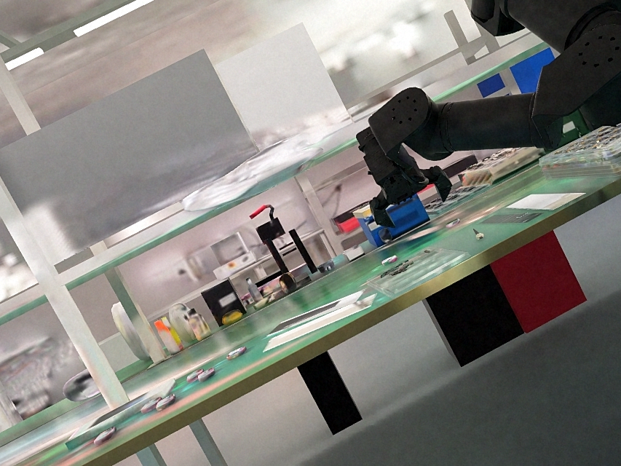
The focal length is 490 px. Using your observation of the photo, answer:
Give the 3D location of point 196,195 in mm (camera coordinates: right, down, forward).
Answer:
(-301, -98, 1311)

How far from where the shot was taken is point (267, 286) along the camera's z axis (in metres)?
2.073

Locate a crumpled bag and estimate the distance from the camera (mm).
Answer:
(278,161), 1305 mm

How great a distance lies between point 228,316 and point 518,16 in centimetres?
138.2

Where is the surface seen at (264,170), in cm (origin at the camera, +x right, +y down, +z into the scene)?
(-12.1, -16.5, 130.4)

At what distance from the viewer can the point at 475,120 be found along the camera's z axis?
697 mm

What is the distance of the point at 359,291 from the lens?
126.3 centimetres

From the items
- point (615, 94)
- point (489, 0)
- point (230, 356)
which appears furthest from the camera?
point (230, 356)

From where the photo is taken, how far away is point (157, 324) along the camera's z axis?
1.771 meters

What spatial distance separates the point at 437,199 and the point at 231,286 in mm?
960

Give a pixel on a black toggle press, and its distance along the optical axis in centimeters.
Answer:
(277, 229), 186.0 centimeters

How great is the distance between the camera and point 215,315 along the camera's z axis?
1.877 m

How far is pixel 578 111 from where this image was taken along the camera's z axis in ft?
6.010

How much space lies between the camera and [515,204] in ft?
4.346

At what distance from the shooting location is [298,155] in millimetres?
1310

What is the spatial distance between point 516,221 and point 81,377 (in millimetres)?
1529

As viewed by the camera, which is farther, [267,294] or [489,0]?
[267,294]

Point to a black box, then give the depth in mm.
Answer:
(213, 295), 1873 mm

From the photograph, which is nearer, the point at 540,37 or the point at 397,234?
the point at 540,37

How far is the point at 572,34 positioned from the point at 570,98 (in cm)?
13.9
